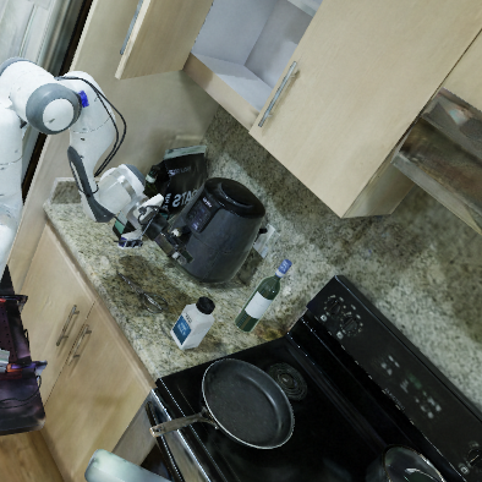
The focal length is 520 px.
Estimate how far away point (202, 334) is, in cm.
159.5
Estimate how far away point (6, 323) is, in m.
1.516
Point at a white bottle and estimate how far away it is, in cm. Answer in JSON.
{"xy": [182, 329], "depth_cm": 158.3}
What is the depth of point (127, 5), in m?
1.539
